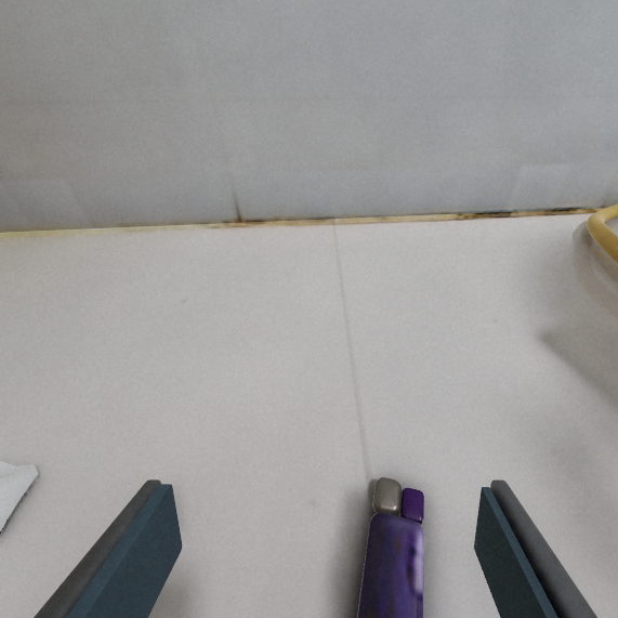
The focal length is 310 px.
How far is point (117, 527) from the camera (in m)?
0.066
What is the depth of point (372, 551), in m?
0.123
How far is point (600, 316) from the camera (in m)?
0.243
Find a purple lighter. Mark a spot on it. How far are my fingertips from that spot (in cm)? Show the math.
Where the fingertips would meet: pixel (326, 515), depth ≈ 8.1 cm
Purple lighter: pixel (385, 559), depth ≈ 12.1 cm
Forward = object depth - fingertip depth = 12.1 - 8.1 = 4.0 cm
Right of the fingertips ≈ 2.1 cm
Down from the fingertips ≈ 4.7 cm
Straight-line distance = √(forward² + right² + down²) = √(4.0² + 2.1² + 4.7²) = 6.5 cm
